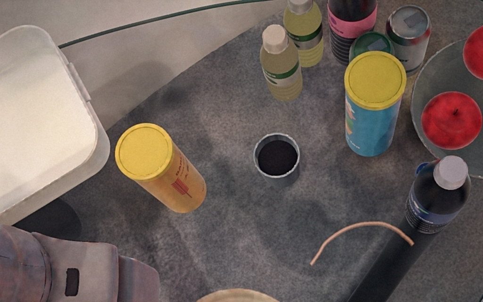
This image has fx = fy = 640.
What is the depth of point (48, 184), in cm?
87.3
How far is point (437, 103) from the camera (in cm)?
82.5
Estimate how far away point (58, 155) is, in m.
0.965
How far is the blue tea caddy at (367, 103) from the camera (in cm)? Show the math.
Physical size ≈ 6.5 cm
Edge pixels: (345, 103), (400, 103)
Apparent size = 400 - 345 = 55 px
Depth = focal length * physical size / apparent size = 640 * 6.5 / 55 = 75.6 cm
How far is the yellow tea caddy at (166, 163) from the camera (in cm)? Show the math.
Physical size ≈ 6.3 cm
Edge pixels: (143, 187), (180, 150)
Apparent size = sqrt((180 - 143)^2 + (187 - 150)^2) = 52 px
Depth = focal length * physical size / apparent size = 640 * 6.3 / 52 = 77.5 cm
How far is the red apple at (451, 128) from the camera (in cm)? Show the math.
Physical size ≈ 7.5 cm
Edge pixels: (451, 91), (451, 149)
Apparent size = 149 - 91 = 58 px
Depth = focal length * physical size / apparent size = 640 * 7.5 / 58 = 82.8 cm
